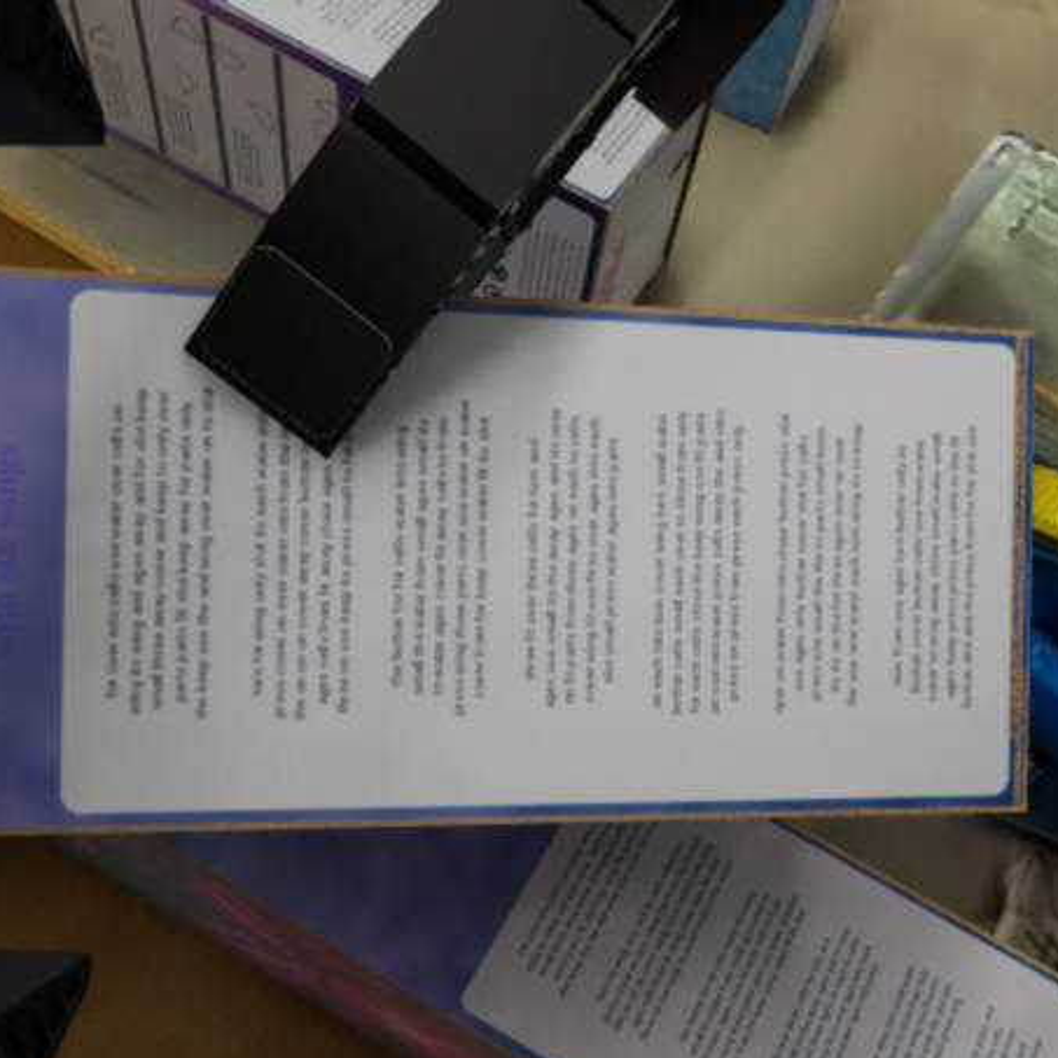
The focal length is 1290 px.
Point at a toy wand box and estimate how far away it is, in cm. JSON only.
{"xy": [804, 627], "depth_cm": 21.8}
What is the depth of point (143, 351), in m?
0.196
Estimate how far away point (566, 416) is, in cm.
21.0
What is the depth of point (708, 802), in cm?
21.5
